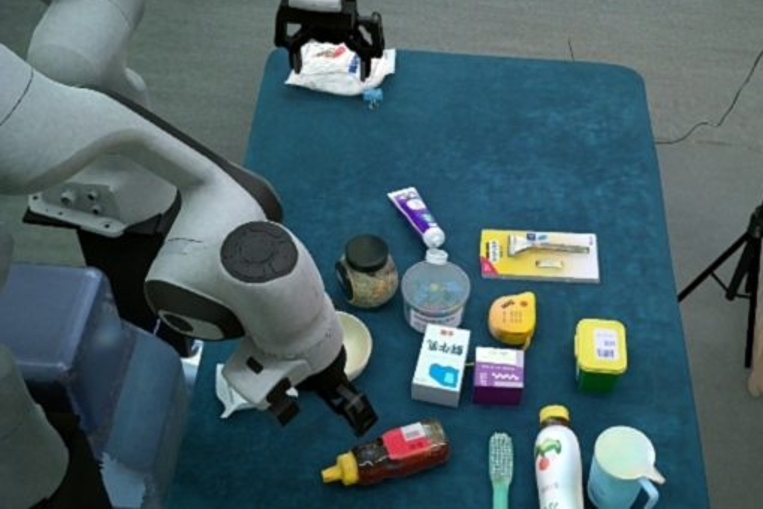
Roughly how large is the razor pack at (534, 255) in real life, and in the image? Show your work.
Real span ≈ 18.7 cm
Edge pixels: (480, 253), (598, 259)
Span in the image = √((598 - 480)² + (259 - 253)²) = 118 px
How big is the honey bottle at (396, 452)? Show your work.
Real span ≈ 12.5 cm
Edge pixels: (354, 467), (445, 437)
Span in the image = √((445 - 354)² + (467 - 437)²) = 96 px
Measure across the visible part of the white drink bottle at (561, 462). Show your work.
Real span ≈ 5.8 cm
Edge pixels: (535, 464), (580, 462)
Span in the image = √((580 - 535)² + (464 - 462)²) = 45 px
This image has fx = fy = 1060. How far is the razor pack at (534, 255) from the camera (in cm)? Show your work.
Depth = focal length × real span / span in the image = 1060 × 18.7 / 118 = 168.0 cm
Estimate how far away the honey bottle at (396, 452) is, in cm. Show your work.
Depth = focal length × real span / span in the image = 1060 × 12.5 / 96 = 138.0 cm
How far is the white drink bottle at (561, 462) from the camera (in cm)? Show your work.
Depth = focal length × real span / span in the image = 1060 × 5.8 / 45 = 136.6 cm
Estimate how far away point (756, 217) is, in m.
2.28
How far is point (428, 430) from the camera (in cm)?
139.6
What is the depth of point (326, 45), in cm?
195.3
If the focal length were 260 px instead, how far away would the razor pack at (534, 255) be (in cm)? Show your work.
Depth = focal length × real span / span in the image = 260 × 18.7 / 118 = 41.2 cm
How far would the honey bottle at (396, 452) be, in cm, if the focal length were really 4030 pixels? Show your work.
Depth = focal length × real span / span in the image = 4030 × 12.5 / 96 = 524.7 cm
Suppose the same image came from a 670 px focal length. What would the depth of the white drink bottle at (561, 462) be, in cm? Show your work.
Depth = focal length × real span / span in the image = 670 × 5.8 / 45 = 86.4 cm
